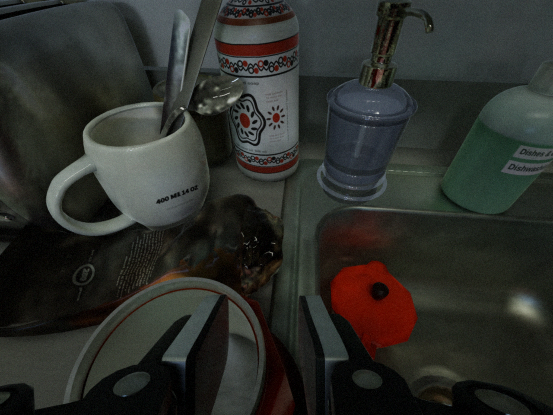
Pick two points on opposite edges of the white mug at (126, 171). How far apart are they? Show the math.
Actual size ≈ 11.5 cm
Opposite edges: (120, 106), (131, 225)
Apparent size = √((131 - 120)² + (225 - 106)²) = 120 px
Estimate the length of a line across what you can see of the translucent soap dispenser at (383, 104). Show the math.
Actual size ≈ 7.8 cm
Opposite edges: (336, 86), (411, 115)
Apparent size = √((411 - 336)² + (115 - 86)²) = 80 px
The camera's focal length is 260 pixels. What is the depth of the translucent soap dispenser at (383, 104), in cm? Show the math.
Distance from the camera = focal length × actual size / apparent size = 260 × 7.8 / 80 = 25.4 cm
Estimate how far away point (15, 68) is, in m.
0.20
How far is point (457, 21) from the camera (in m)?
0.32
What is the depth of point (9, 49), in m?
0.20
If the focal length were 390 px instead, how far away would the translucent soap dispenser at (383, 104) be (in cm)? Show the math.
Distance from the camera = focal length × actual size / apparent size = 390 × 7.8 / 80 = 38.0 cm
